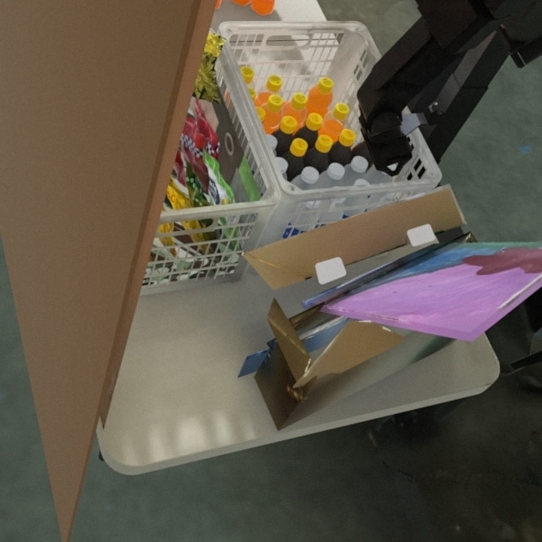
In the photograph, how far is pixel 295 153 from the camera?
1428 mm

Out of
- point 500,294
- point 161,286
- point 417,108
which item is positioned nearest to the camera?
point 500,294

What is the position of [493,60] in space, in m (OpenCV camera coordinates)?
(0.468, -0.443, 1.687)

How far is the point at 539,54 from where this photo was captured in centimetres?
139.7

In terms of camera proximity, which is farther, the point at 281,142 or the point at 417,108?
the point at 417,108

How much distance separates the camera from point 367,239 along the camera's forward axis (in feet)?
4.267

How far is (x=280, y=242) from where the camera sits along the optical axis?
4.014 ft

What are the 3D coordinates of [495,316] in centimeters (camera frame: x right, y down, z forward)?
(28.9, 5.8, 103.5)

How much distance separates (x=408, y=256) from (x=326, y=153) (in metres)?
0.254

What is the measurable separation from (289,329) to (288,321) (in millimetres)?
18

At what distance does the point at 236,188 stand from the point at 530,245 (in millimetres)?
508

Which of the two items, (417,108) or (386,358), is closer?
(386,358)

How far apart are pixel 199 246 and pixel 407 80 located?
42.2cm

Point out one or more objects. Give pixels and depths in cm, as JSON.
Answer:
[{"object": "dark green snack bag", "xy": [200, 199], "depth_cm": 129.1}, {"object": "white drink crate", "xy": [349, 60], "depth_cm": 163.3}, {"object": "white snack crate", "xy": [261, 220], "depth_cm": 129.9}, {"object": "purple painted board", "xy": [449, 276], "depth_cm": 121.6}, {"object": "green white snack bag", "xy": [221, 193], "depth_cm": 131.5}, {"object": "brown cardboard box", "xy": [319, 385], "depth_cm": 120.1}]

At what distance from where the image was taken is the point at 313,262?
1.246 metres

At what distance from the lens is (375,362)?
1.281m

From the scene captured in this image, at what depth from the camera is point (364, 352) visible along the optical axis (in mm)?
1128

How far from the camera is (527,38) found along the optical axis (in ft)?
4.307
